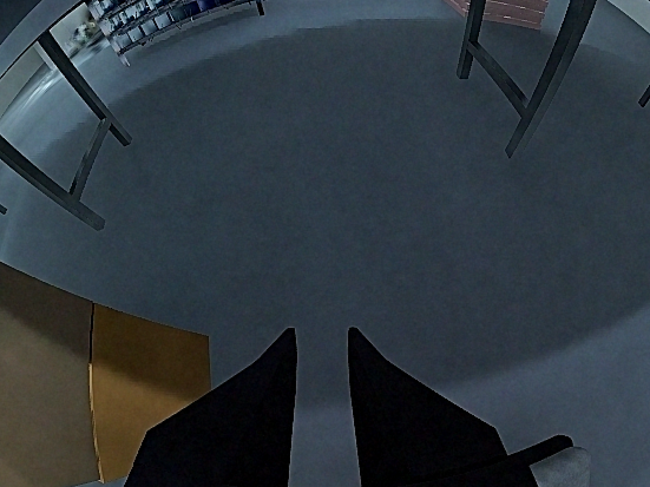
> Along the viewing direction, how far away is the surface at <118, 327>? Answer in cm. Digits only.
35.3
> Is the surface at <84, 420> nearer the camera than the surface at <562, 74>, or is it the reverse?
surface at <84, 420>
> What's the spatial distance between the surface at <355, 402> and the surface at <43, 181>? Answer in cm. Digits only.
104.9
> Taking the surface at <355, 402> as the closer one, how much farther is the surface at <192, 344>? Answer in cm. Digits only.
47.4
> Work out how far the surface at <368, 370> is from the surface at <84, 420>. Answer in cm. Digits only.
42.1
